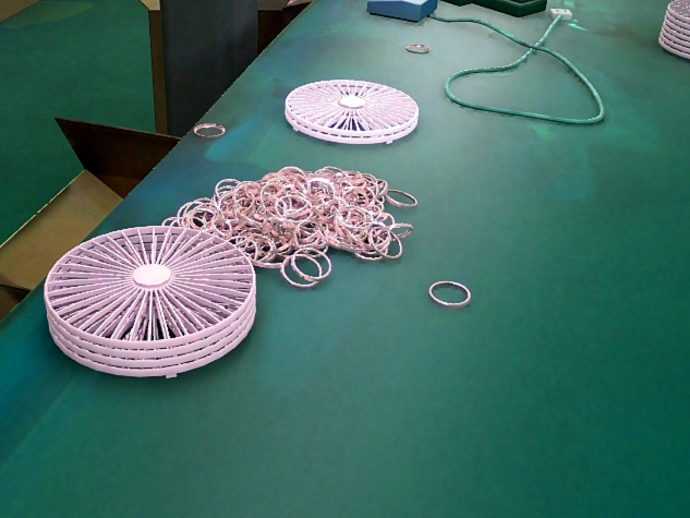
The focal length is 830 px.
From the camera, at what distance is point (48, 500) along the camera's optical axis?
440 millimetres

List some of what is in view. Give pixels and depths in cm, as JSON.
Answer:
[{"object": "cord", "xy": [500, 31], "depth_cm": 114.5}, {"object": "pink grille", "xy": [180, 281], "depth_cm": 56.2}]

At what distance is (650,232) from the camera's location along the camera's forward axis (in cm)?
72.6

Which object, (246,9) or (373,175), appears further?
(246,9)

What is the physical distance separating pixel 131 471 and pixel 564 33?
964mm

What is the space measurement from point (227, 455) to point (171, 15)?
114.9cm

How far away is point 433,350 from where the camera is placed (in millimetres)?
569

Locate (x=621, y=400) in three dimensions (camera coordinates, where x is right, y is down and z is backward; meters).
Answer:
(0.177, 0.091, -0.539)

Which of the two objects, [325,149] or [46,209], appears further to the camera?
[46,209]

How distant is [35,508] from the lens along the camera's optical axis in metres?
0.43

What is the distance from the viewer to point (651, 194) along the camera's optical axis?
78.8cm

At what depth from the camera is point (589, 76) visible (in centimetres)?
105.2

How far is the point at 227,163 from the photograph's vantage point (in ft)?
2.58

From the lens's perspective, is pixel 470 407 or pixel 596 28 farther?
pixel 596 28

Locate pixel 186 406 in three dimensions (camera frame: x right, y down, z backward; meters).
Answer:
(-0.096, 0.090, -0.507)

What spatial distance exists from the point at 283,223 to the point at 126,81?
2.49m

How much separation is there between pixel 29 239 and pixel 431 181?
2.386ft

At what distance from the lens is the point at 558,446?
1.640 feet
